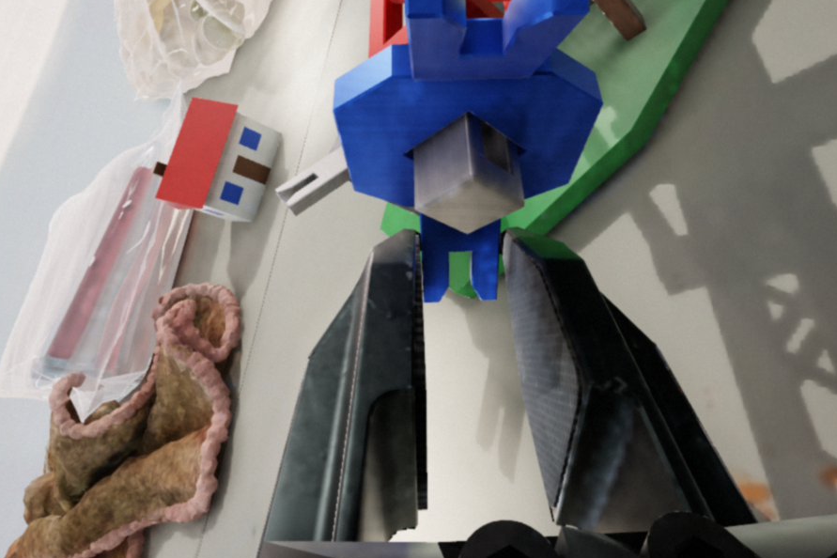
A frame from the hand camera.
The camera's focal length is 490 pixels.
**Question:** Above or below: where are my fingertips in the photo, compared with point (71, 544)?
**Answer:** above

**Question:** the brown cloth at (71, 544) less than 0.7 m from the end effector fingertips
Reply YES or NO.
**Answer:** YES

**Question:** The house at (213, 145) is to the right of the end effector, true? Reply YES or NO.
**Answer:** NO

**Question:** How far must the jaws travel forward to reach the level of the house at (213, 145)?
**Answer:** 21.1 cm

